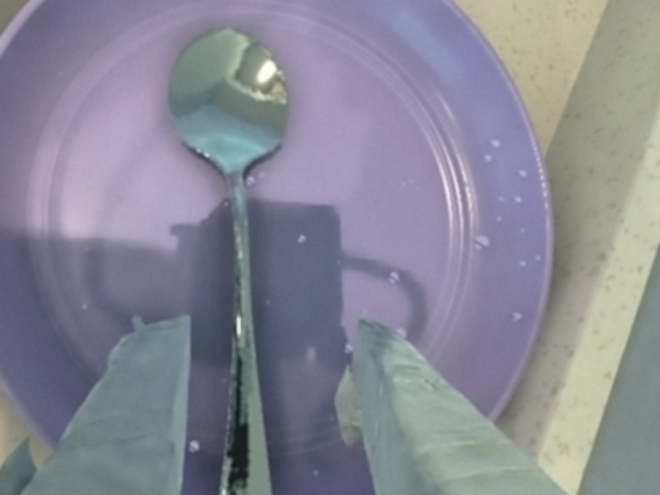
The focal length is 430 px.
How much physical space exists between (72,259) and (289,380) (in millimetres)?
88

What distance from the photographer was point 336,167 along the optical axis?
0.173 metres

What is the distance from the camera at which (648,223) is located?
0.182 metres

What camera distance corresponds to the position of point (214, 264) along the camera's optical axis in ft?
0.482

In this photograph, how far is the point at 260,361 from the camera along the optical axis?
0.498 feet

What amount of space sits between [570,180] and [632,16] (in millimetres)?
87

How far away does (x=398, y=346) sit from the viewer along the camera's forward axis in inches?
3.74

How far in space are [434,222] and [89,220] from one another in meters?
0.135

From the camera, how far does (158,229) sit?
139 mm

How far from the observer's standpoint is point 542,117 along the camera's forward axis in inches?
9.04

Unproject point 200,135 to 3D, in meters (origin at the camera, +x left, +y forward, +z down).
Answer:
(0.049, 0.143, -0.039)

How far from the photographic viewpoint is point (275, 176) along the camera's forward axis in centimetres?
16.1

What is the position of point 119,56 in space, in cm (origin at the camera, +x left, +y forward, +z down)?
(7.7, 13.6, -6.7)

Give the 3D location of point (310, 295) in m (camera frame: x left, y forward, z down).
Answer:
(0.013, 0.163, 0.018)

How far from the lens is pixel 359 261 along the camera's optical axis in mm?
174
